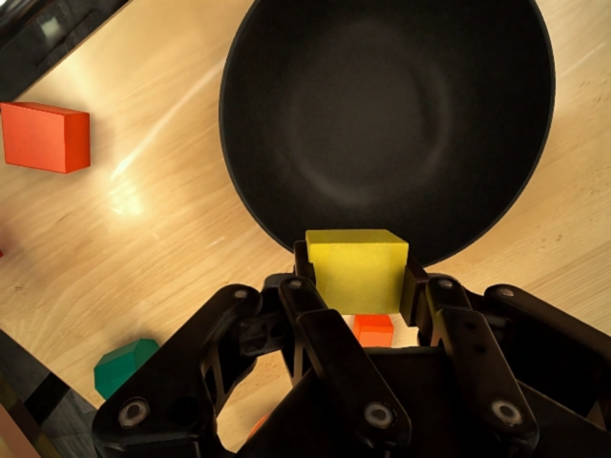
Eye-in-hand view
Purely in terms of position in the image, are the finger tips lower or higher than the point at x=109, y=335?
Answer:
higher
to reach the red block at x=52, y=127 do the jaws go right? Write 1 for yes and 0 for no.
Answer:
0
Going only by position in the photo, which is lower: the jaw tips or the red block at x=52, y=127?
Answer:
the jaw tips
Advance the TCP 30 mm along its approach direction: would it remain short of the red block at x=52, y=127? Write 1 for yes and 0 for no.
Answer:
1
